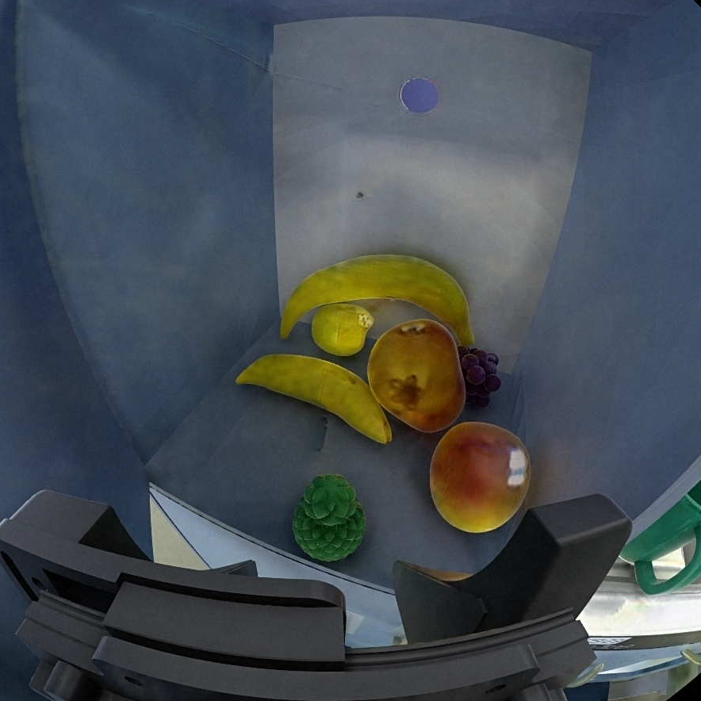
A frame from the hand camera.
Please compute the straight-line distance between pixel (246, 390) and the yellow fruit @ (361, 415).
~0.114m
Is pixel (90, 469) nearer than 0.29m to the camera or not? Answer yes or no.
Yes.
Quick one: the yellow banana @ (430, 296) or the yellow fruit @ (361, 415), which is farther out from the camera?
That's the yellow banana.
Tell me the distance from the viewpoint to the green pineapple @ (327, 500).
About 0.152m from the camera.
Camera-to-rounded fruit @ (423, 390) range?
Roughly 0.228m from the viewpoint.
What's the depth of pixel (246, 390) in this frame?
Somewhere near 0.297m.
